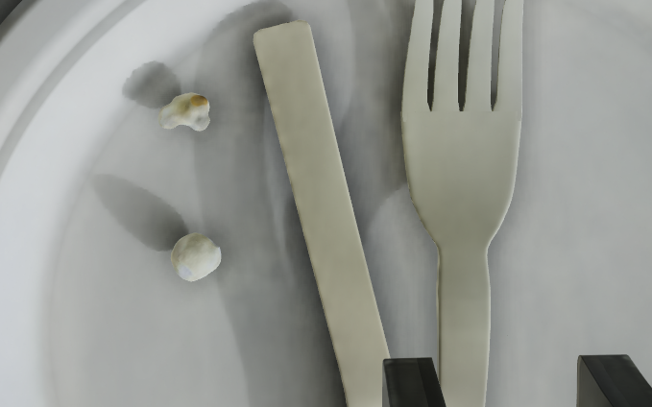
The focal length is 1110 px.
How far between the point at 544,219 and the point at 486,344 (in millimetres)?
31

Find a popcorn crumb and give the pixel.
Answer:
(181, 109)

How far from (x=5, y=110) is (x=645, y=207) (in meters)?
0.135

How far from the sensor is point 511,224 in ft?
0.792

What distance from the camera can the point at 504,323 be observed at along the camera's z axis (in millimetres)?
246

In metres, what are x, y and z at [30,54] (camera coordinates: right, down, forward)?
(-0.057, -0.029, 0.214)

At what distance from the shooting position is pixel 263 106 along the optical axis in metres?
0.235

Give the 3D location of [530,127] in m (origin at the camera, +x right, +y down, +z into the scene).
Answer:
(0.044, -0.016, 0.237)

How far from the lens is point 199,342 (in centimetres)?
24.6

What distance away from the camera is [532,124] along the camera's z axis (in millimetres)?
237

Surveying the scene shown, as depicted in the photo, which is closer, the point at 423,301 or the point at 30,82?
the point at 30,82

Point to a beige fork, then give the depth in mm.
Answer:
[454,212], 232 mm

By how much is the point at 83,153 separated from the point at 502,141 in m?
0.088

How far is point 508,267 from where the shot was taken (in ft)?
0.799

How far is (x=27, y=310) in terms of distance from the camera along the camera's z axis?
241 millimetres

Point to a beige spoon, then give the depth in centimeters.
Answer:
[303,155], 22.7 centimeters

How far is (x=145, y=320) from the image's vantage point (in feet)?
0.803

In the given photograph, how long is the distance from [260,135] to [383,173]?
27mm
